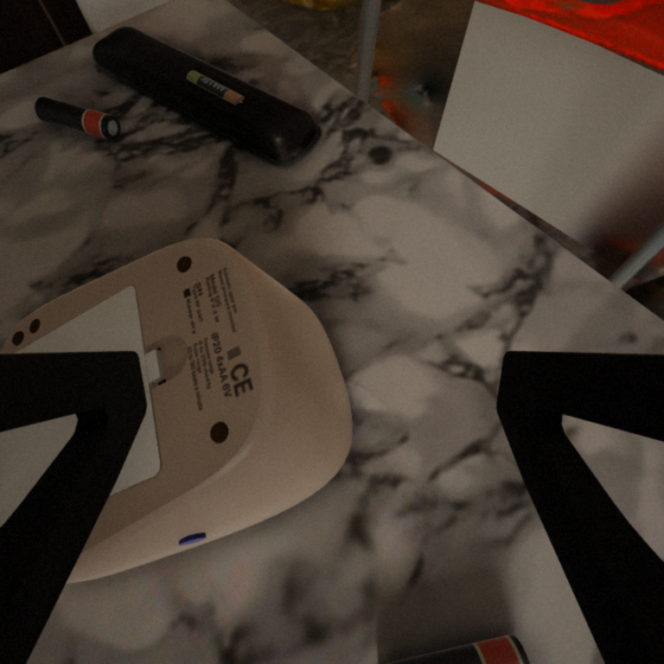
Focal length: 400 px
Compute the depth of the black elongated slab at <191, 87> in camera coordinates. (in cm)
25 centimeters

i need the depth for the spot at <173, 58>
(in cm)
26 centimeters

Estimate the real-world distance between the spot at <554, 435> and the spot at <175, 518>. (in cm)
11 centimeters

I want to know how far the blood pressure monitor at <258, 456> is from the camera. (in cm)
11 centimeters

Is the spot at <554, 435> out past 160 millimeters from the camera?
no

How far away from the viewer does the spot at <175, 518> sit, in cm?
12 centimeters

